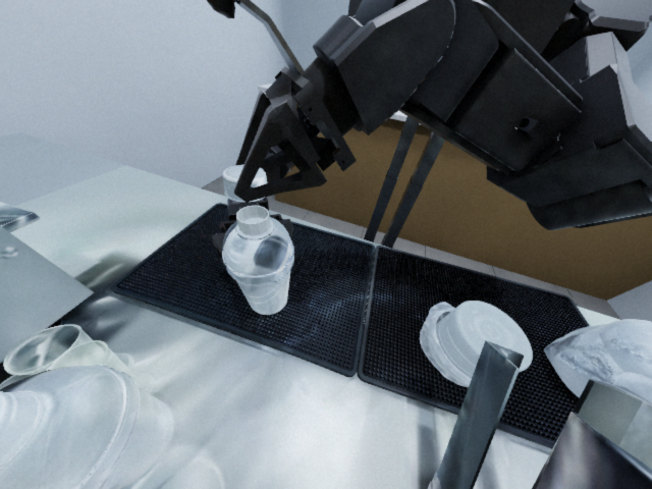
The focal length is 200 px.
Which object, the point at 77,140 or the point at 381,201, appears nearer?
the point at 381,201

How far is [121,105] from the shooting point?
4.433ft

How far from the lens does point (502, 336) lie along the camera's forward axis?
0.273m

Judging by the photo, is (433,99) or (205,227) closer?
(433,99)

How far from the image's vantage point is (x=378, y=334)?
0.353 m

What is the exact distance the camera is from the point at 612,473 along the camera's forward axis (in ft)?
0.316

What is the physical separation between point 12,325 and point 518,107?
582 mm

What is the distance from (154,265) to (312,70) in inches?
17.91

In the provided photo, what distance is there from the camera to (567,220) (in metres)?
0.258

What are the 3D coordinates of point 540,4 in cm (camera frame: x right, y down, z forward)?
(37.1, -41.5, 34.2)

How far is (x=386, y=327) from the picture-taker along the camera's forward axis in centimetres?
36.4

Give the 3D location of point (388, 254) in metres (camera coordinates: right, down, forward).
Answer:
(0.158, 0.024, 0.498)

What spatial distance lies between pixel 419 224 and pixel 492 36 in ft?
5.842

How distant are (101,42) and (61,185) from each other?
136.4 cm

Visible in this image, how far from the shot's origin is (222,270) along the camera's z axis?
411mm

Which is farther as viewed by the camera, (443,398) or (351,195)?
(351,195)

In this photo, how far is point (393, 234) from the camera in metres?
0.906
